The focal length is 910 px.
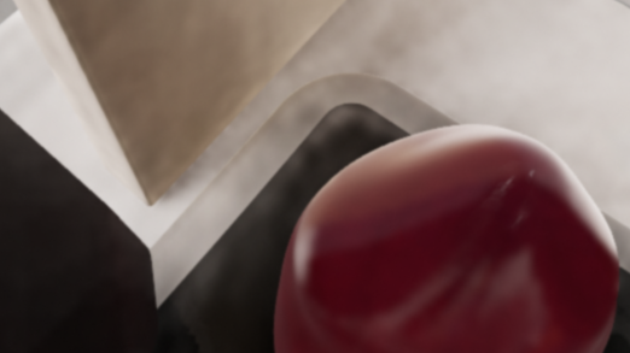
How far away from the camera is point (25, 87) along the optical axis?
142 mm

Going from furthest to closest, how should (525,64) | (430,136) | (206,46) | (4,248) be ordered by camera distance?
(525,64) → (206,46) → (430,136) → (4,248)

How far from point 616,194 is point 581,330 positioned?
0.05 meters

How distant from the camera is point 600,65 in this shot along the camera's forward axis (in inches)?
5.52

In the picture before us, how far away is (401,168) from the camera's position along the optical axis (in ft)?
0.28

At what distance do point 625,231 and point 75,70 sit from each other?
75 mm

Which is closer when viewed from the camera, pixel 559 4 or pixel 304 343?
pixel 304 343

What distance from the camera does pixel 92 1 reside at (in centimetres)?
9.6

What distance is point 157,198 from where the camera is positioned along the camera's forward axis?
13.2 cm

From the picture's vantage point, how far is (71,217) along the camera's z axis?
0.261ft

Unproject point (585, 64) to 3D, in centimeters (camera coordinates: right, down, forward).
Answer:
(4.3, -1.8, 14.1)

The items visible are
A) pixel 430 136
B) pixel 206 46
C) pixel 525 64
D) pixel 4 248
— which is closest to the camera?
pixel 4 248

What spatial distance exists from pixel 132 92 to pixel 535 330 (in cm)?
5.8

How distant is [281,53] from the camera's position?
0.14 meters

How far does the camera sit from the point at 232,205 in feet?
0.42

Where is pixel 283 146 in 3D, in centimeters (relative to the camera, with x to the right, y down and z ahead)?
(-0.5, -0.4, 13.1)

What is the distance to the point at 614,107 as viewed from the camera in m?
0.14

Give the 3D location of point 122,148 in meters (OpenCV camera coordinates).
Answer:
(-0.025, -0.004, 0.117)

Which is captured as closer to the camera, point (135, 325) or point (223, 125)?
point (135, 325)

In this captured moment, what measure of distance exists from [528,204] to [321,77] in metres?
0.07
